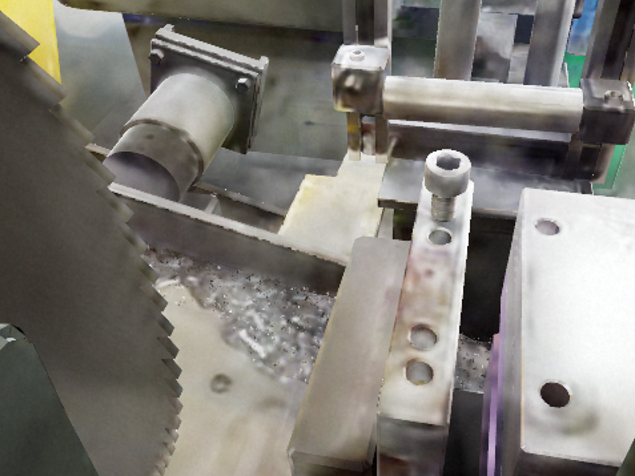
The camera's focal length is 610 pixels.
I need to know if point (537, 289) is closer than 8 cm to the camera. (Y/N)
N
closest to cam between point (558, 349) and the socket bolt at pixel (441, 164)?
Point (558, 349)
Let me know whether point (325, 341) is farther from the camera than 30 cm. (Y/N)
N
